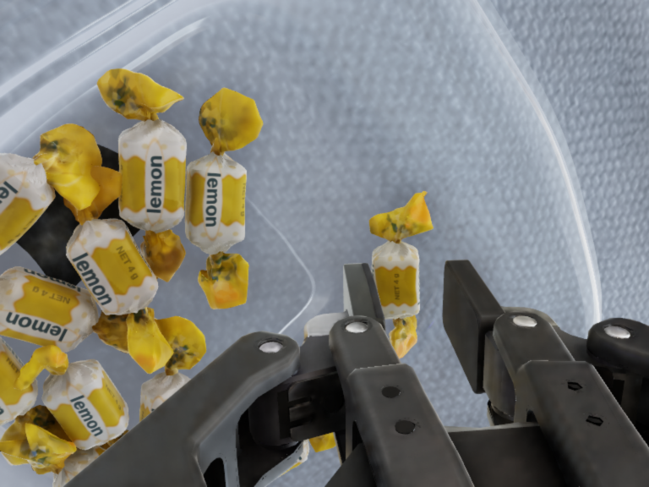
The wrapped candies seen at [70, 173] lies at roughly 13.3 cm from the camera.
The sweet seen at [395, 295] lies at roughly 17.9 cm from the camera.
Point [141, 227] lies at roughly 14.3 cm from the camera.
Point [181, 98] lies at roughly 13.5 cm from the camera.
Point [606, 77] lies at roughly 20.4 cm from the camera.
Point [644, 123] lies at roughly 21.8 cm from the camera.
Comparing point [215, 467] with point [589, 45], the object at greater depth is point [589, 45].
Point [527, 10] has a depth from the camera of 18.4 cm.
